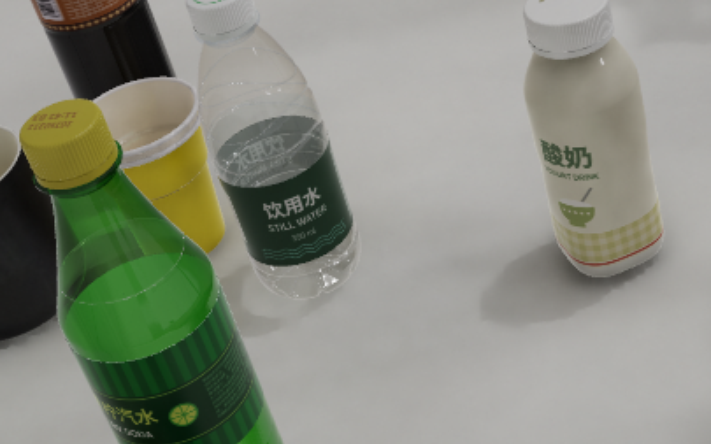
Tell me the distance between the camera and the clear water bottle at x=244, y=136.
Options: 1.308 m | 0.425 m | 2.296 m | 0.745 m
Answer: 0.745 m
Depth of point x=666, y=186 from the viewer?
Options: 1.780 m | 0.815 m
Answer: 0.815 m
Could you tell me how far apart point x=323, y=297 and the clear water bottle at x=244, y=136 really are?
Options: 0.200 m | 0.113 m | 0.037 m | 0.064 m
Answer: 0.113 m
